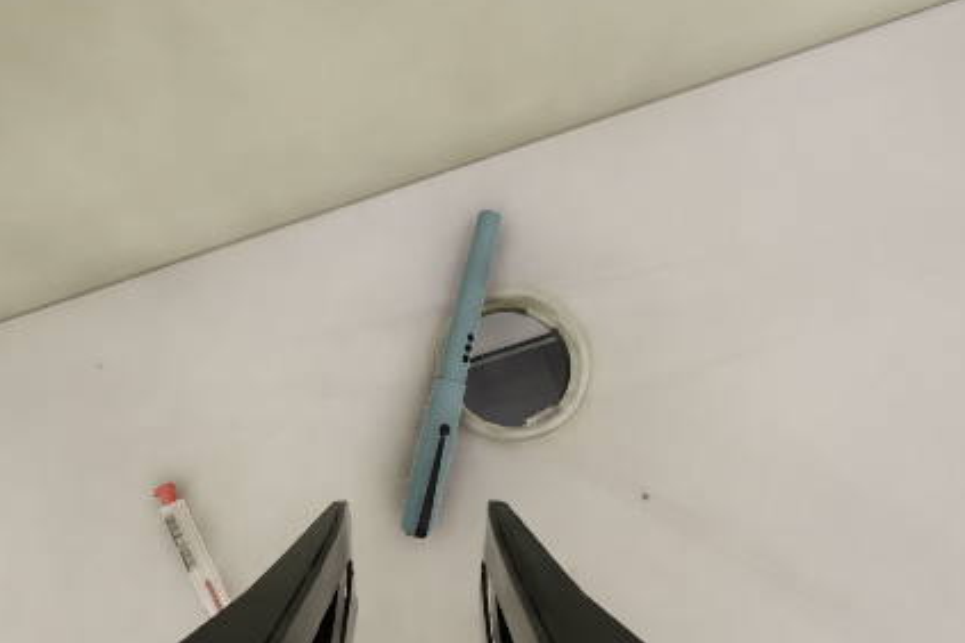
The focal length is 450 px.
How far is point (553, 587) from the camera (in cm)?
6.4
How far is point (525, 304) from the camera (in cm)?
20.3
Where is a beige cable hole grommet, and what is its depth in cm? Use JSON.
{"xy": [541, 304], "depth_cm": 19.9}
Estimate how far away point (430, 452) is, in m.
0.179
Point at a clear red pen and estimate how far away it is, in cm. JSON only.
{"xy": [208, 584], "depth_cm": 18.9}
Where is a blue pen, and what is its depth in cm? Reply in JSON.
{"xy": [489, 224], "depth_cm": 19.4}
